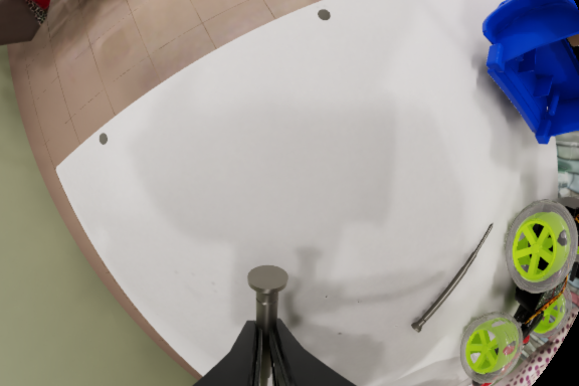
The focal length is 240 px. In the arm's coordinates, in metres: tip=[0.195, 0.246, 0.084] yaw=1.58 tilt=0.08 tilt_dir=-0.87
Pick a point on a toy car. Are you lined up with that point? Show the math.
Toy car: at (480, 325)
Spot straight below the gripper: (267, 286)
Error right in the picture ≈ 0.188 m
Error up in the picture ≈ -0.063 m
Picture right, in the arm's axes = (cos(yaw), sin(yaw)) = (cos(1.58), sin(1.58)) = (-0.009, 1.000)
Picture up, in the arm's axes = (-sin(yaw), cos(yaw)) = (-1.000, -0.009)
Move = error right × picture right + error up × picture up = 0.188 × (-0.009, 1.000) + (-0.063) × (-1.000, -0.009) = (0.061, 0.189) m
New position = tip + move = (0.195, 0.246) + (0.061, 0.189) = (0.256, 0.435) m
Length of the move = √(0.061² + 0.189²) = 0.199 m
Lined up (within 0.02 m)? 0.199 ≥ 0.02, so no
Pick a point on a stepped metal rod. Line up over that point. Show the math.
Stepped metal rod: at (430, 312)
Spot straight below the gripper: (267, 286)
Error right in the picture ≈ 0.123 m
Error up in the picture ≈ -0.035 m
Picture right, in the arm's axes = (cos(yaw), sin(yaw)) = (cos(1.58), sin(1.58)) = (-0.009, 1.000)
Picture up, in the arm's axes = (-sin(yaw), cos(yaw)) = (-1.000, -0.009)
Move = error right × picture right + error up × picture up = 0.123 × (-0.009, 1.000) + (-0.035) × (-1.000, -0.009) = (0.034, 0.123) m
New position = tip + move = (0.195, 0.246) + (0.034, 0.123) = (0.229, 0.369) m
Length of the move = √(0.034² + 0.123²) = 0.128 m
Lined up before the move (within 0.02 m)? 0.128 ≥ 0.02, so no
